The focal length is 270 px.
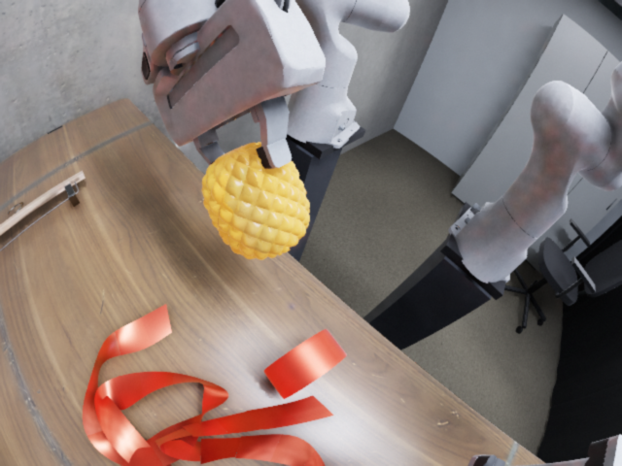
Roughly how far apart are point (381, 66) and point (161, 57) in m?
1.929

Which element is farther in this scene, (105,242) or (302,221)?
(105,242)

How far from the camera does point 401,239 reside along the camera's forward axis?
68.10 inches

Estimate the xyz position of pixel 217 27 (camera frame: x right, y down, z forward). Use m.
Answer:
(-0.059, -0.130, 0.128)

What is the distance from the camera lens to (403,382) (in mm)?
328

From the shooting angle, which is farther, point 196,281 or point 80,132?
point 80,132

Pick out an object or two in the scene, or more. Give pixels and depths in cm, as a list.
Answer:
- wooden trouser hanger (70,192): 34.3 cm
- yellow bumpy ornament (240,206): 18.8 cm
- red ribbon (183,447): 20.3 cm

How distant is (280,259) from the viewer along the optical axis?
40.9 centimetres

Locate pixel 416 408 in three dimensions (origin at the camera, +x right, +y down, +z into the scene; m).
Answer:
(0.150, 0.250, 0.306)

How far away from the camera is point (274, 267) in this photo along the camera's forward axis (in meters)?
0.398

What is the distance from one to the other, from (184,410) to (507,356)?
1.931 meters

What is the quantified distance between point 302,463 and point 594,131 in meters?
0.566

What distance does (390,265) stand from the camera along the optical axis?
157.2 centimetres

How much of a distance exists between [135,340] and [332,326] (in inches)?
10.64

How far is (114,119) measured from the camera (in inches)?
20.95

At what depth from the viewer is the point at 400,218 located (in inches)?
72.88

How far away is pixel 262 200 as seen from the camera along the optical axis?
0.189m
